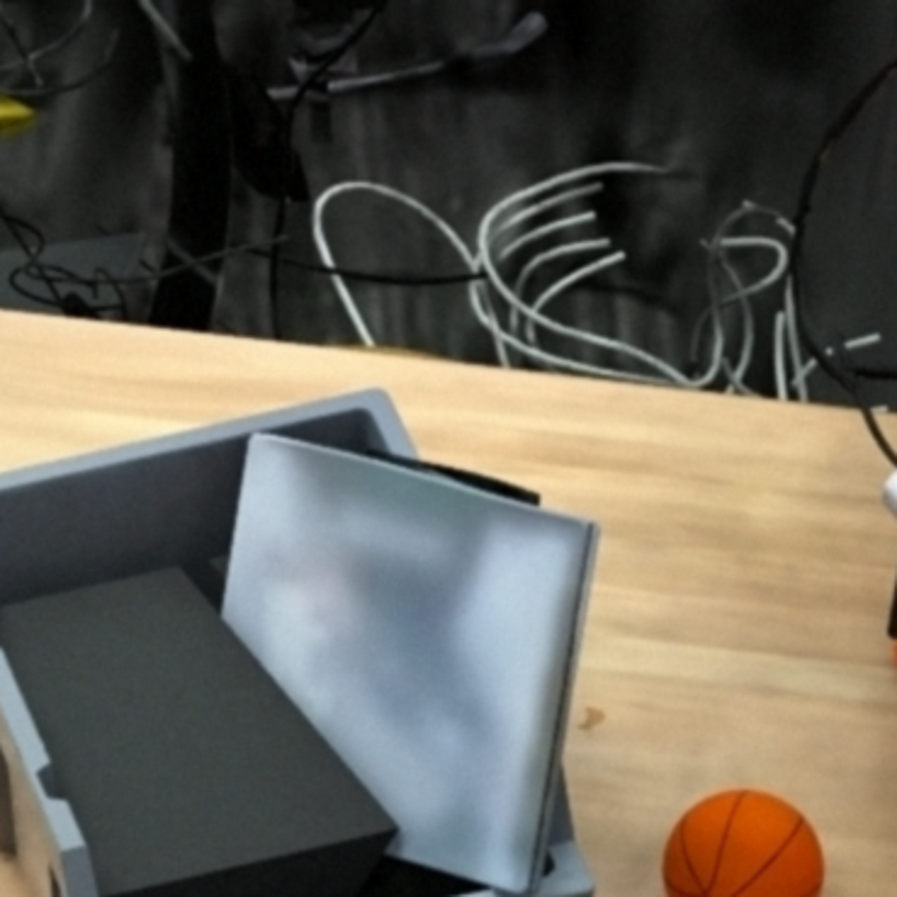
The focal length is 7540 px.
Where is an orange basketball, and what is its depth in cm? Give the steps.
Location: (735, 869)
Edges: (661, 869), (823, 869)
Apparent size = 823 - 661 = 162 px
Actual size: about 8.7 cm
Distance from the camera = focal length * actual size / apparent size = 7540 * 8.7 / 162 = 404.9 cm
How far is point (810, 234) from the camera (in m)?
5.997
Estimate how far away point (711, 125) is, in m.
6.095
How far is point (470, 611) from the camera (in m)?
4.007
